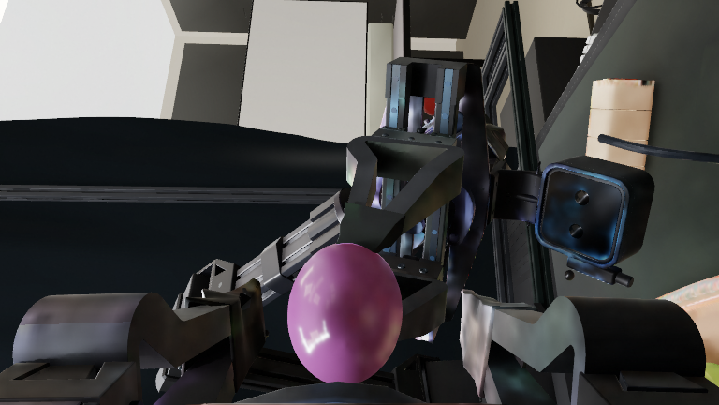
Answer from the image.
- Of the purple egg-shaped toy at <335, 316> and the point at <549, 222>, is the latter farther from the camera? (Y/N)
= Y.
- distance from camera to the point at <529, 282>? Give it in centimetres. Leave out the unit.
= 78.6
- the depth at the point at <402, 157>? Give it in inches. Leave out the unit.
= 10.3
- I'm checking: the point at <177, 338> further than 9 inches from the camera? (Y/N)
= N.
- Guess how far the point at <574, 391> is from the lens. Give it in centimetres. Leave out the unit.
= 9.3
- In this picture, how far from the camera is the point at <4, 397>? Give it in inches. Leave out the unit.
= 3.1
